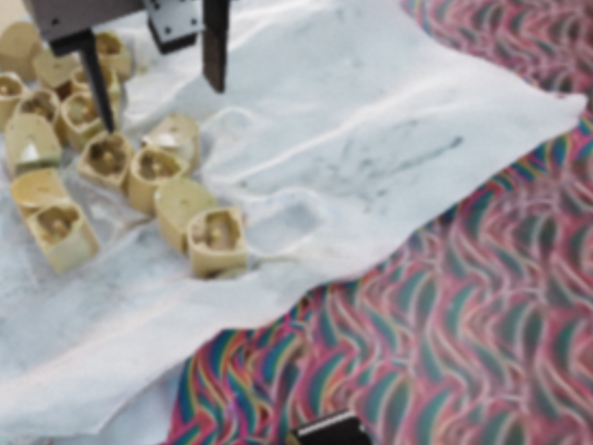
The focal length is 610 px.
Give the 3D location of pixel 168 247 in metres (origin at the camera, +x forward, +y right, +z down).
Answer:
(0.533, -0.116, 0.023)

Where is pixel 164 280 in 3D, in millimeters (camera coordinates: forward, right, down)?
(504, -114, 50)

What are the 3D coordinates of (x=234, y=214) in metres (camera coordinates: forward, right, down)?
(0.506, -0.054, -0.005)

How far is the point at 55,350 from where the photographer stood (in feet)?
1.48

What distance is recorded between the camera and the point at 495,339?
51.1 cm

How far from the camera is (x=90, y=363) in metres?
0.39

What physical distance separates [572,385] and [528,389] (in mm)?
32

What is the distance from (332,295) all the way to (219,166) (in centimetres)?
16.4

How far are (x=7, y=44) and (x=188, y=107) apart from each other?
0.22m

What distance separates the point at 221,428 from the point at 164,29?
27.9 cm

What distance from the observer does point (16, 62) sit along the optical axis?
2.087 ft

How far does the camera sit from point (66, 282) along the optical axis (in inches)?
19.15

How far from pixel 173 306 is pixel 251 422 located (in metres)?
0.10

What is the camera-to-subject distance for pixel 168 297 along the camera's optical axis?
1.555 ft

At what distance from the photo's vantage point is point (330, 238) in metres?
0.53

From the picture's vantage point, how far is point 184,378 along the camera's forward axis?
46.0 cm

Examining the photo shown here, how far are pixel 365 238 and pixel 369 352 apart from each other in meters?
0.10

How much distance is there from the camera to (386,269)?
21.36 inches
